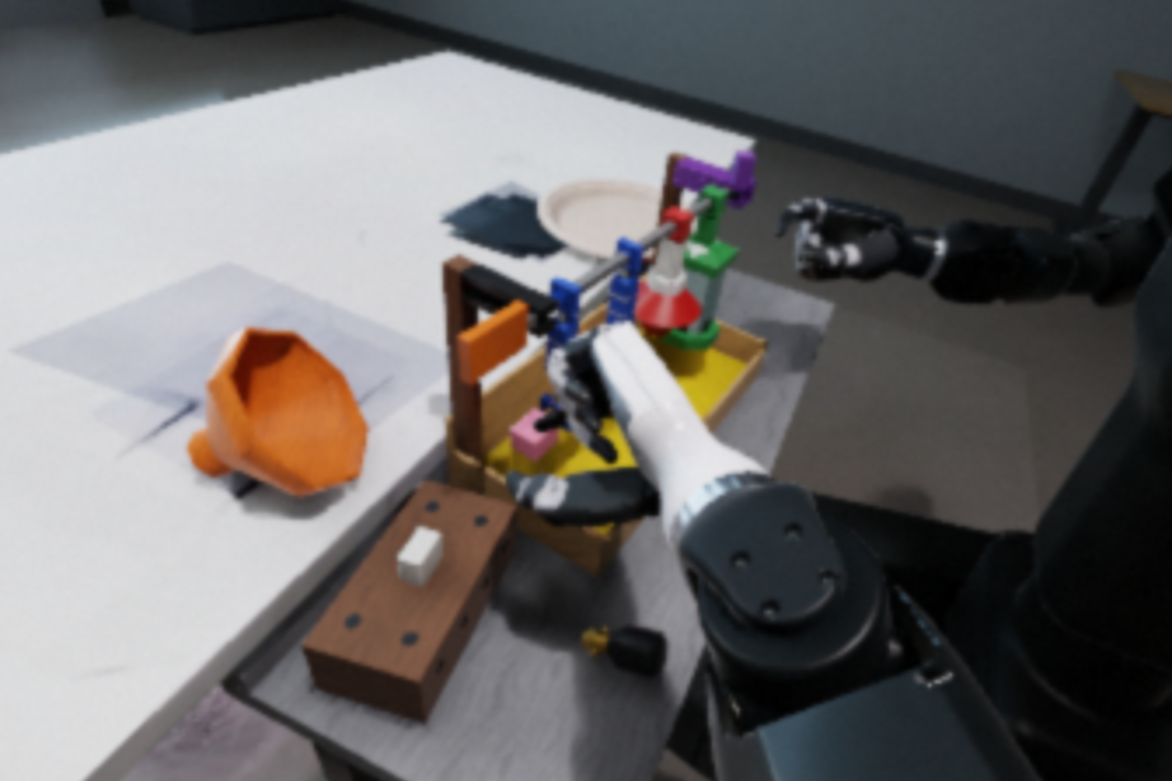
Is the brown block's width bigger than 190 millimeters?
no
Please compare the funnel and the green hanging toy and say which is nearer to the camera.
the funnel
Give the depth of the bulb @ (619, 646) relative to the camera.
434 millimeters
